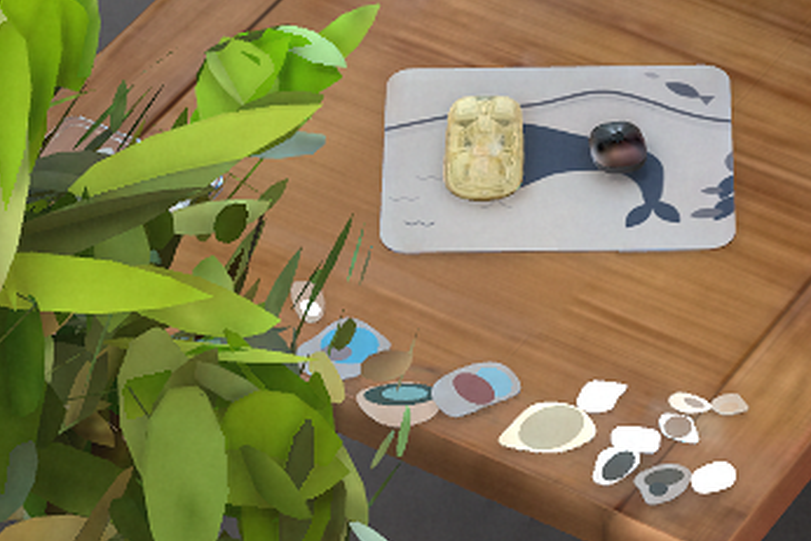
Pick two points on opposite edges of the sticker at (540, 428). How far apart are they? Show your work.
Physical size ≈ 6.3 cm
Edges: (506, 428), (594, 428)
Size in pixels = 594 - 506 = 88 px
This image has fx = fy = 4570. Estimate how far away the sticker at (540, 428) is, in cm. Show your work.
Depth = focal length · physical size / size in pixels = 4570 · 6.3 / 88 = 327.2 cm
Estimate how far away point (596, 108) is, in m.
3.51
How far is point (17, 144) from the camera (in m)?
2.47
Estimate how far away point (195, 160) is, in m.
2.59
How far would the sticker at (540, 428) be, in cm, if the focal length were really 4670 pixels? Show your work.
Depth = focal length · physical size / size in pixels = 4670 · 6.3 / 88 = 334.3 cm
